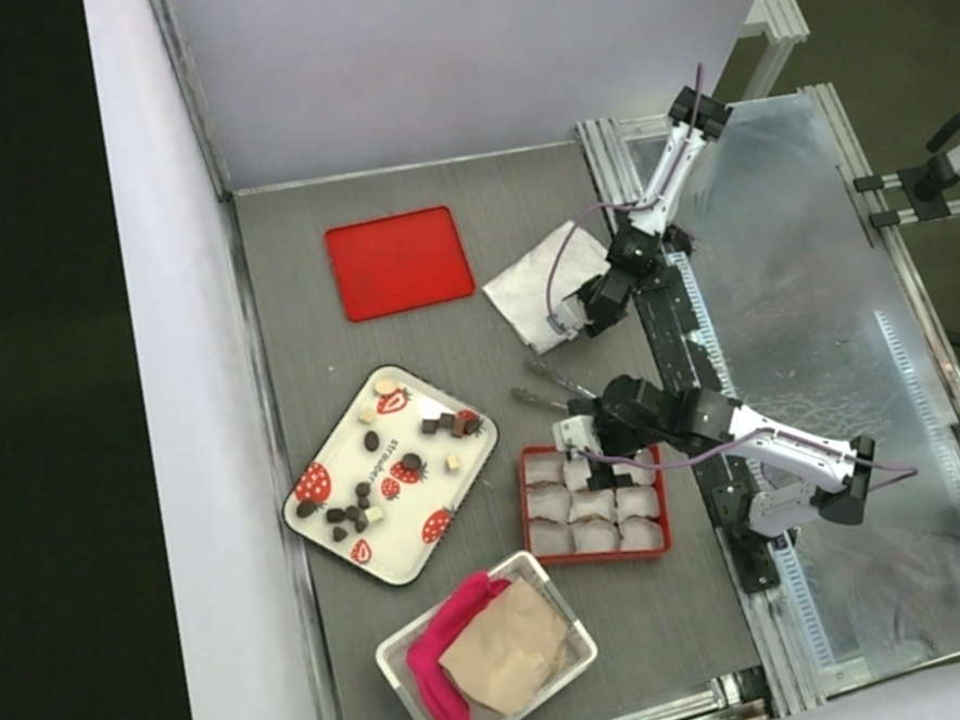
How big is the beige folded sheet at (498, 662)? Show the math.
Real size: about 20.1 cm
Edge pixels: (463, 698), (553, 608)
Size in the image = sqrt((553 - 463)^2 + (698 - 608)^2) = 127 px
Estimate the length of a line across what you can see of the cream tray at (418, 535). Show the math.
Real size: about 35.1 cm
Edge pixels: (340, 559), (440, 387)
Size in the image = sqrt((440 - 340)^2 + (559 - 387)^2) = 199 px
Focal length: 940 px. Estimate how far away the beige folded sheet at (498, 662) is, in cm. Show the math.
Distance from the camera = focal length * real size / size in the image = 940 * 20.1 / 127 = 148.8 cm
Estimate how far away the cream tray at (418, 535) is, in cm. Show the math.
Distance from the camera = focal length * real size / size in the image = 940 * 35.1 / 199 = 165.8 cm
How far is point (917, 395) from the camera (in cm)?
185.3
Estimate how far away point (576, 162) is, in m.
1.940
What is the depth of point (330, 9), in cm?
149.7
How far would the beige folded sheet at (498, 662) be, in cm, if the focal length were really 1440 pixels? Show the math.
Distance from the camera = focal length * real size / size in the image = 1440 * 20.1 / 127 = 227.9 cm
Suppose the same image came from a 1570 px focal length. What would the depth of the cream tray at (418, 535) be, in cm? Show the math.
Distance from the camera = focal length * real size / size in the image = 1570 * 35.1 / 199 = 276.9 cm
